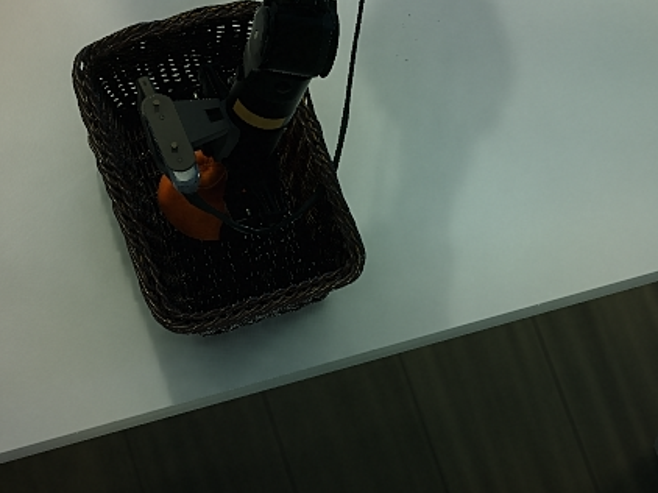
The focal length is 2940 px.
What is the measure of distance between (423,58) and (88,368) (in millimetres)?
437

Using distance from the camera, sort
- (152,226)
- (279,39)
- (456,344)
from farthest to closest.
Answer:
(456,344) → (152,226) → (279,39)

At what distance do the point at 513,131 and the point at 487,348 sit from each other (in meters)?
0.758

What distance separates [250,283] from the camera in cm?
261.1

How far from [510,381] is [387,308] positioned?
81.0cm

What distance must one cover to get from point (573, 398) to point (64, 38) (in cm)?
94.0

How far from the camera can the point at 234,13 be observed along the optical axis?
8.631ft

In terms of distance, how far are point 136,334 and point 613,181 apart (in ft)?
1.512

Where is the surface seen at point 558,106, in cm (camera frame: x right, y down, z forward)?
(21.3, -12.9, 272.0)

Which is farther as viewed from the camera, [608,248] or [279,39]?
[608,248]

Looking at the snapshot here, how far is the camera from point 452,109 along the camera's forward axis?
2.713 metres

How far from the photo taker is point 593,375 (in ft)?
11.230

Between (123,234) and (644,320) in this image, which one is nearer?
(123,234)

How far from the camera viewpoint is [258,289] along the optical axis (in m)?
2.611

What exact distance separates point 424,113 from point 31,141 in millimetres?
361

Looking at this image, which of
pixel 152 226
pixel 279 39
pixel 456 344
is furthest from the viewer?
pixel 456 344

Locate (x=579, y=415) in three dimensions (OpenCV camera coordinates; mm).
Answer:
(290, 196, 3401)

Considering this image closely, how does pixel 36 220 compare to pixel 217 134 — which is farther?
pixel 36 220

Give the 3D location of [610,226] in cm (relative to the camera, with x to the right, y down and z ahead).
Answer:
(25.6, -1.8, 267.1)

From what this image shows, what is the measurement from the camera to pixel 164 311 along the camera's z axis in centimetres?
251.4

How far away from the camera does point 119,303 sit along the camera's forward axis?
261.6 cm

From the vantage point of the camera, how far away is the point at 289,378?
260.7 cm

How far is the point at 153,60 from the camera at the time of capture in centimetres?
264.9
